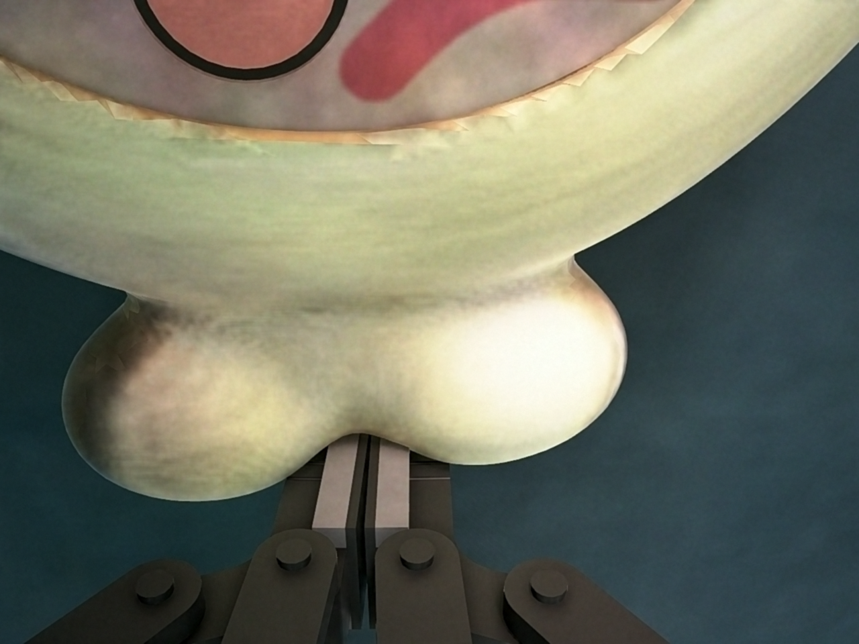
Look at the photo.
fingertip line-up move for point (817, 256): right 4in and up 0in
hand lateral shift for point (660, 580): right 3in
point (718, 457) lateral side relative to the gripper: right
